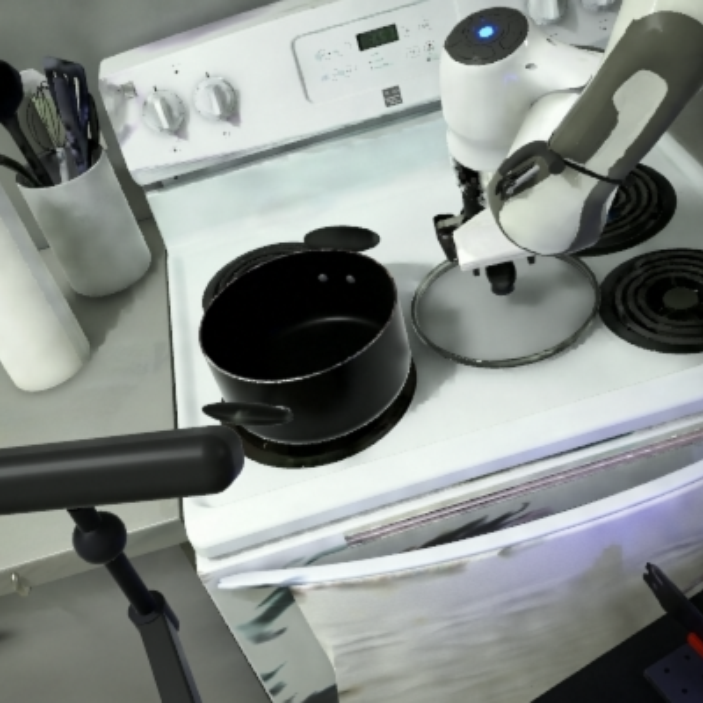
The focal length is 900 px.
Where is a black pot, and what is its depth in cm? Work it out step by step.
Location: (308, 366)
Edge pixels: (205, 360), (402, 316)
Size in pixels = sqrt((402 - 205)**2 + (360 - 316)**2) = 202 px
Physical size ~ 23.0 cm
Distance from the camera = focal length * physical size / size in pixels = 900 * 23.0 / 202 = 102.5 cm
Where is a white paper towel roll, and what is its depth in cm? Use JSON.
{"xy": [7, 317], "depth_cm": 107.7}
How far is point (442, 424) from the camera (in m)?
0.981
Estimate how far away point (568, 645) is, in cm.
111.1
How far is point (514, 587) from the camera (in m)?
0.978
